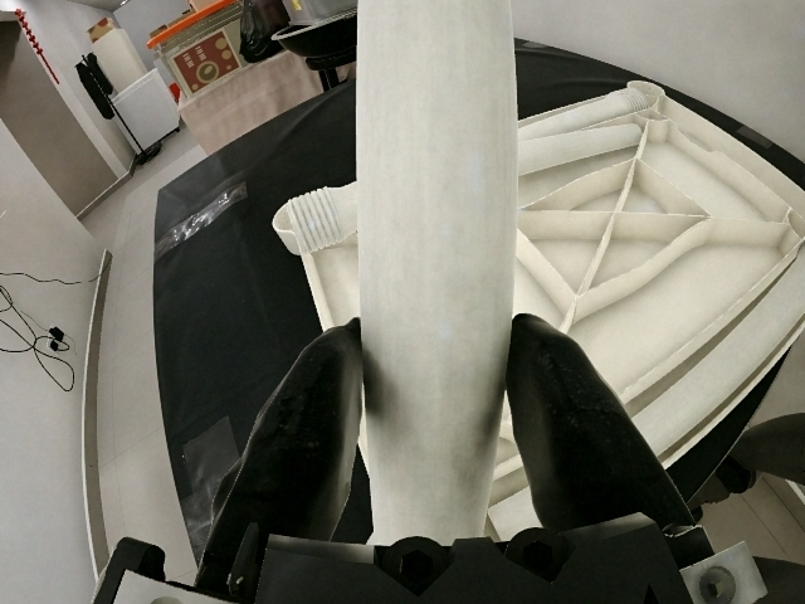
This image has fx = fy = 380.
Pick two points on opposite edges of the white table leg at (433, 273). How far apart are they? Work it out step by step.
True size ~ 3.4 cm
Edges: (358, 273), (515, 273)
Apparent size = 515 - 358 = 157 px
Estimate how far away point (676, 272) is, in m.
0.278
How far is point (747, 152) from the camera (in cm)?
30.3
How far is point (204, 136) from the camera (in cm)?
133.3
